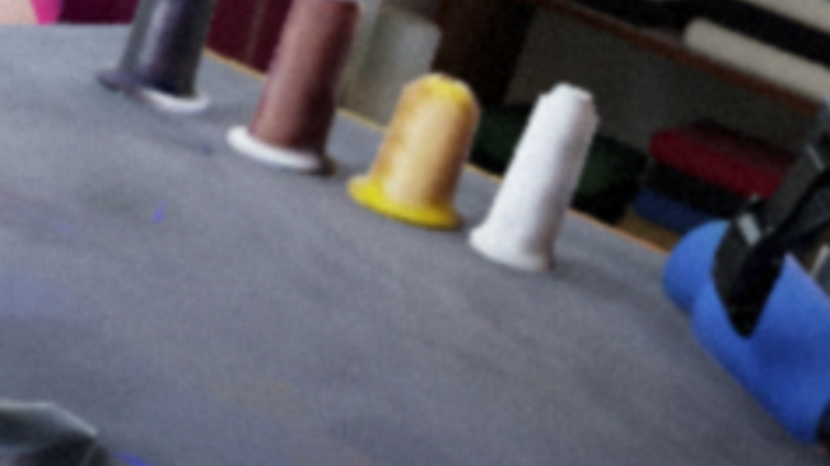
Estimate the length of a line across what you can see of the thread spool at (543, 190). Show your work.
True span ≈ 11.9 cm
Opposite edges: (507, 264), (591, 96)
Apparent span = √((591 − 507)² + (264 − 96)²) = 188 px
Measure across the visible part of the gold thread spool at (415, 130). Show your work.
True span ≈ 9.5 cm
Opposite edges: (403, 223), (422, 77)
Apparent span = √((422 − 403)² + (223 − 77)²) = 147 px
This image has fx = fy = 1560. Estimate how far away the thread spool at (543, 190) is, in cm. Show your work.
Depth = focal length × true span / apparent span = 1560 × 11.9 / 188 = 98.7 cm
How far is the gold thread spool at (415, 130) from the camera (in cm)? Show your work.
Depth = focal length × true span / apparent span = 1560 × 9.5 / 147 = 100.8 cm
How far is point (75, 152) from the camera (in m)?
0.91
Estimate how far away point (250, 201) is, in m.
0.94
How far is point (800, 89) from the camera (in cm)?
248.3
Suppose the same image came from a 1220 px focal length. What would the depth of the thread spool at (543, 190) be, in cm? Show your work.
Depth = focal length × true span / apparent span = 1220 × 11.9 / 188 = 77.2 cm
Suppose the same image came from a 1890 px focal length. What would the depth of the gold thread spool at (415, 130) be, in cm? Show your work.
Depth = focal length × true span / apparent span = 1890 × 9.5 / 147 = 122.1 cm
